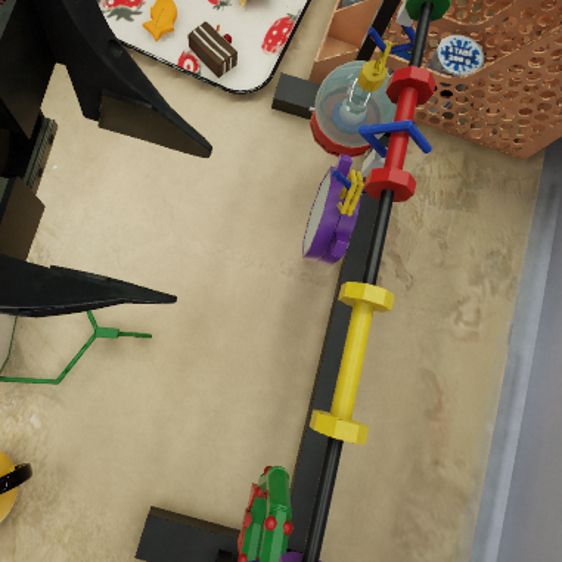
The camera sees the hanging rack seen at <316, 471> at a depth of 0.468 m.
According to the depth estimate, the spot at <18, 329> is 0.458 m from the camera.
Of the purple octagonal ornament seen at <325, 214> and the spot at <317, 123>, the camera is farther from the spot at <317, 123>.
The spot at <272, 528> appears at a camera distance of 0.251 m.
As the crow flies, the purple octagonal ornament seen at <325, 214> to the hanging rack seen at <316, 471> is 0.294 m.
